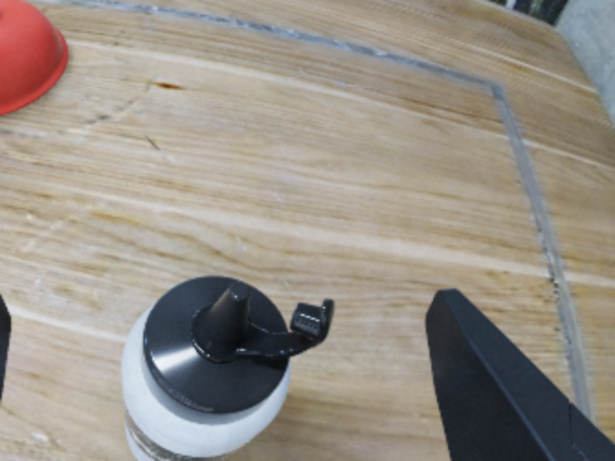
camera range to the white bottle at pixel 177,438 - 6 inches.
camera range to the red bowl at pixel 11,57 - 14 inches.
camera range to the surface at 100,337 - 12 inches.
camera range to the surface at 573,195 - 21 inches.
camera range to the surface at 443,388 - 4 inches.
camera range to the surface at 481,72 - 24 inches.
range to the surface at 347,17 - 23 inches.
